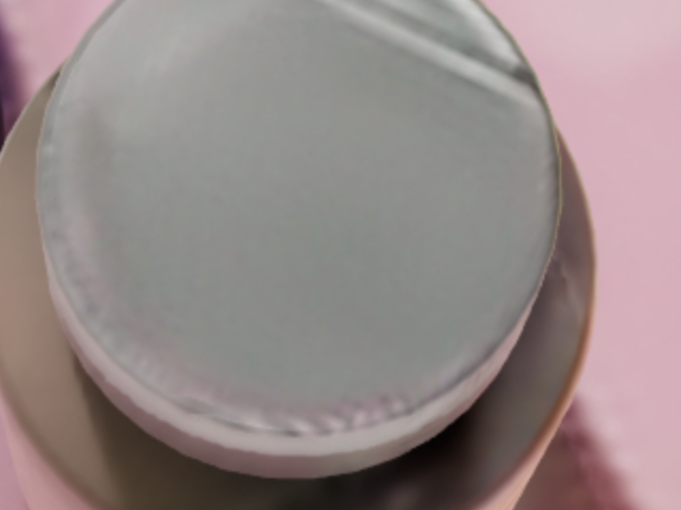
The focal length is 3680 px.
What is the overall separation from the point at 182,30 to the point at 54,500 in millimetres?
62

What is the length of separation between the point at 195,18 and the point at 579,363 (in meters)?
0.05

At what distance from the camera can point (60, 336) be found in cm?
32.8

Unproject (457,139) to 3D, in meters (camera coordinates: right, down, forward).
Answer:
(0.010, -0.010, 0.307)

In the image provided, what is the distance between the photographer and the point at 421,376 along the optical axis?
302 mm

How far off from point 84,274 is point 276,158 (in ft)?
0.06

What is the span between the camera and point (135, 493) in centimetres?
32.8

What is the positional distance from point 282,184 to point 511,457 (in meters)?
0.04

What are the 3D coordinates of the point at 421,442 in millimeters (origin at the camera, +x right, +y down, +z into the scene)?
(7, 16, 321)

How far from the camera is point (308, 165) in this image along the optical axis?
12.03 inches

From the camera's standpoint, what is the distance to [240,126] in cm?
30.6

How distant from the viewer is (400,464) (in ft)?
1.07

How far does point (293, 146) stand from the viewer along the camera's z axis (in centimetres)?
30.6

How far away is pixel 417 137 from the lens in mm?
307

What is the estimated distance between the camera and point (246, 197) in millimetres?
305

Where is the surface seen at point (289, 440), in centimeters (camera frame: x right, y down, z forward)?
(-0.4, 1.5, 30.3)

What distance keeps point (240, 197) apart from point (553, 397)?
0.141 ft
